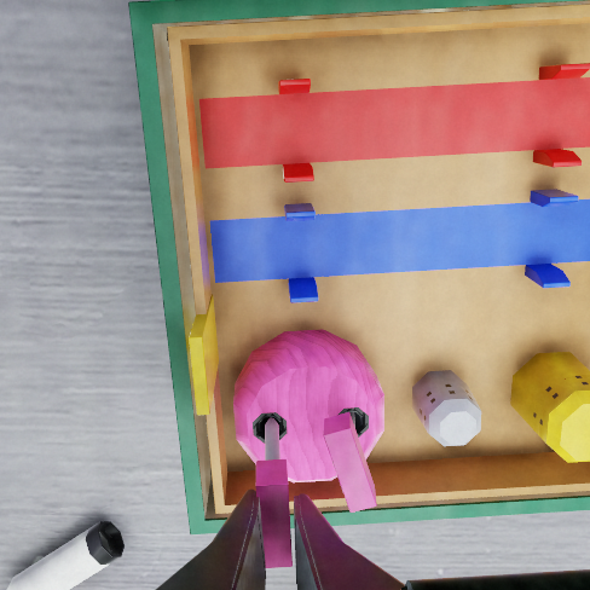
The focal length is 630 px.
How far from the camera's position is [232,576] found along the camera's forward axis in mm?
90

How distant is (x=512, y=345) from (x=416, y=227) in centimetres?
5.0

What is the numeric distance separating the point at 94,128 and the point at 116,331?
82 millimetres

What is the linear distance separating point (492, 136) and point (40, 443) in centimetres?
22.3

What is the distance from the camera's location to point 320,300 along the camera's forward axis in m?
0.192

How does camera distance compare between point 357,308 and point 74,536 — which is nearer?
point 357,308

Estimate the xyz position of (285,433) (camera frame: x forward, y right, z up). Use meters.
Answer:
(0.184, -0.003, -0.041)

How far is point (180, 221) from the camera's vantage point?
6.93 inches

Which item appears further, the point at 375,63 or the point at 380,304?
the point at 380,304

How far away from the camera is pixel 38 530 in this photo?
0.943ft

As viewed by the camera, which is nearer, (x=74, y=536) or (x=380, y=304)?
(x=380, y=304)

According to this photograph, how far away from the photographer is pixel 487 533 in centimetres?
30.0

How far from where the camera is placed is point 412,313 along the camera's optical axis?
0.638ft

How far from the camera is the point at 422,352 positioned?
0.651 feet

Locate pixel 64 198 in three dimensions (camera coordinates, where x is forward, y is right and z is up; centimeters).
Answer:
(24.2, -9.0, 3.7)

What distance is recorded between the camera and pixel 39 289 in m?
0.252

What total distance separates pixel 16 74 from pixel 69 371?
4.71 inches
